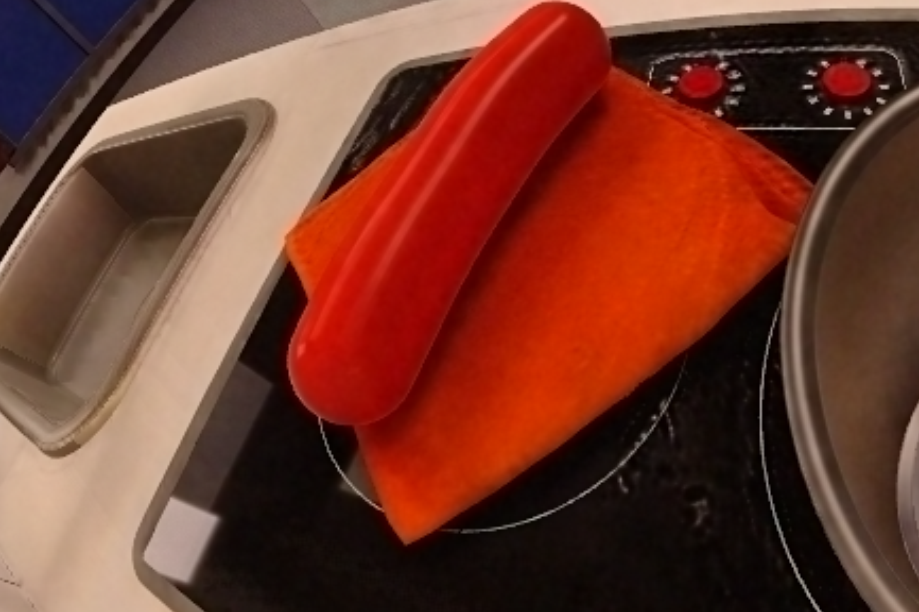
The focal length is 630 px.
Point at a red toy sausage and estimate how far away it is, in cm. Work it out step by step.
Position in the image: (440, 202)
Edge pixels: (387, 172), (487, 235)
Apparent size = √((487 - 387)² + (235 - 172)²) = 118 px
Actual size ≈ 2.5 cm
Distance = focal length · actual size / apparent size = 630 · 2.5 / 118 = 13.3 cm
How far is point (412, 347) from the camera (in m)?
0.118
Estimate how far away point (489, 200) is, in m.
0.127
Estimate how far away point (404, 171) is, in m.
0.127
